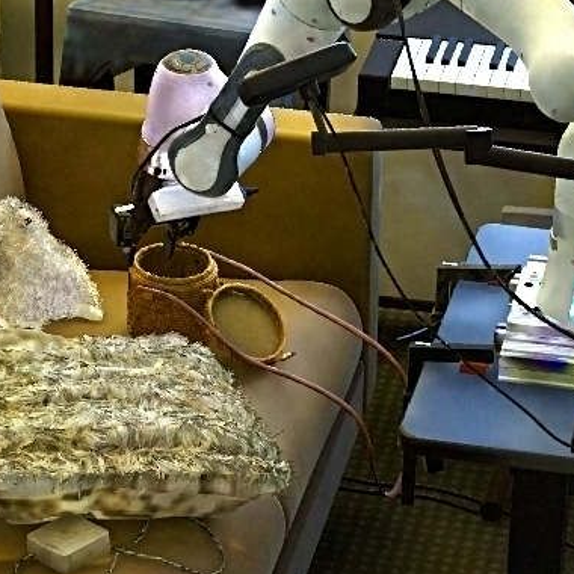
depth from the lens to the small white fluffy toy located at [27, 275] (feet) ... 15
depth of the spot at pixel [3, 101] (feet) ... 16
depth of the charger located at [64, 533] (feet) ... 13
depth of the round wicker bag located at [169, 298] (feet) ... 15
